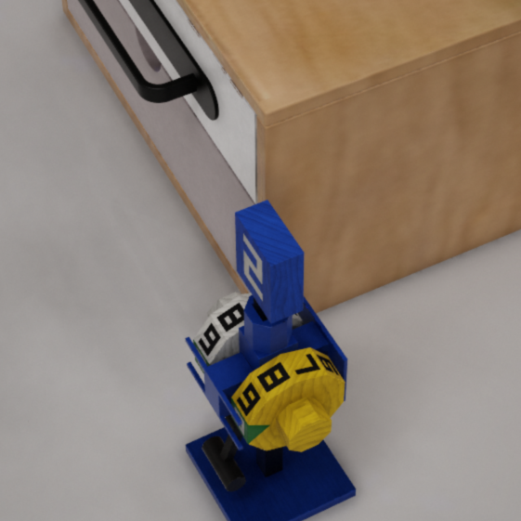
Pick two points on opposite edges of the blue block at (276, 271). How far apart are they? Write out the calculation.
True size ≈ 6.4 cm
Edge pixels: (237, 211), (302, 311)
Apparent size = √((302 - 237)² + (311 - 211)²) = 119 px
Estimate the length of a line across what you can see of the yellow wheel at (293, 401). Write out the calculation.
True size ≈ 6.2 cm
Edge pixels: (242, 434), (339, 373)
Apparent size = √((339 - 242)² + (434 - 373)²) = 115 px
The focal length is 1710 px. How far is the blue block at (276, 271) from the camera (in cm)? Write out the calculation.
Distance from the camera = focal length · true size / apparent size = 1710 · 6.4 / 119 = 92.0 cm
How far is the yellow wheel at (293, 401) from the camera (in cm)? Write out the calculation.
Distance from the camera = focal length · true size / apparent size = 1710 · 6.2 / 115 = 92.2 cm
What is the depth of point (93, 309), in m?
1.123
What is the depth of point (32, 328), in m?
1.115
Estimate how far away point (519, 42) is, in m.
1.009
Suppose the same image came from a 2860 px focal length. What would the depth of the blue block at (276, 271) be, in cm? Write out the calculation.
Distance from the camera = focal length · true size / apparent size = 2860 · 6.4 / 119 = 153.8 cm
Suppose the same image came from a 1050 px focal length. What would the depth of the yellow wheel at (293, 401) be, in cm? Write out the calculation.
Distance from the camera = focal length · true size / apparent size = 1050 · 6.2 / 115 = 56.6 cm
